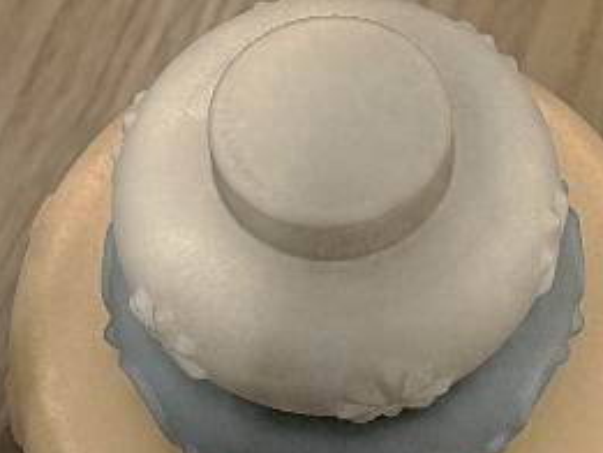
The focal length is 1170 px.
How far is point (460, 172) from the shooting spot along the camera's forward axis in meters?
0.126

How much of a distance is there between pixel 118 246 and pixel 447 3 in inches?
3.66

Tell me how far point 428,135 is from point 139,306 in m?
0.036

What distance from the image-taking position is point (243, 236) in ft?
0.408

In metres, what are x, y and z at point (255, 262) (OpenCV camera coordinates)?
(-0.005, 0.004, 0.123)

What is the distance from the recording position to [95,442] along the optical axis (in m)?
0.154

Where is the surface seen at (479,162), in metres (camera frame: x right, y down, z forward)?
(0.019, -0.007, 0.126)

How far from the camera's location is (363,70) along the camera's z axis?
0.400ft

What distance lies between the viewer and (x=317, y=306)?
0.121m

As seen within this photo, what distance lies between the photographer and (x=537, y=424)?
15.0 cm

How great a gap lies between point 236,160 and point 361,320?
0.068 ft

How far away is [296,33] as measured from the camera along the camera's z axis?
124 millimetres

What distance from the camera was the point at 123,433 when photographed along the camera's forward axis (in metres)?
0.154

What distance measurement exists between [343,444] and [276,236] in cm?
2.8

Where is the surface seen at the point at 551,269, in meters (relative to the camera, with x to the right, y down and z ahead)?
(0.028, 0.005, 0.129)

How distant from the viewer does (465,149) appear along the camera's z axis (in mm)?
127
